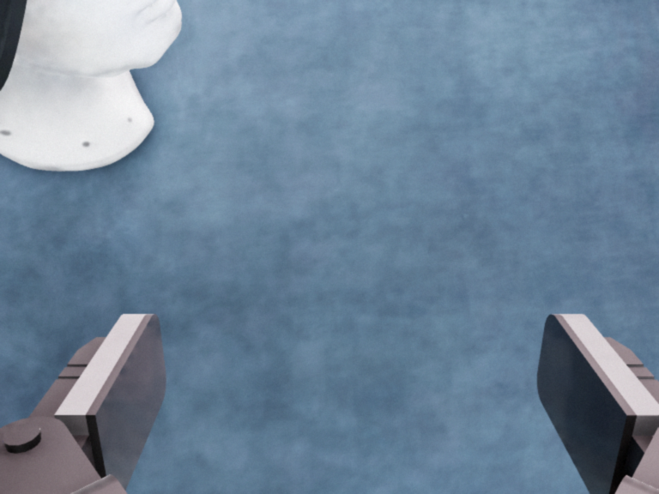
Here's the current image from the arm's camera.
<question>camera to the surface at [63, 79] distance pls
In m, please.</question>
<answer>0.354</answer>
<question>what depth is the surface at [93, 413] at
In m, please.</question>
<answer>0.096</answer>
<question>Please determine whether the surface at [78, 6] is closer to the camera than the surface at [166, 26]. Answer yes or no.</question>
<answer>Yes.</answer>
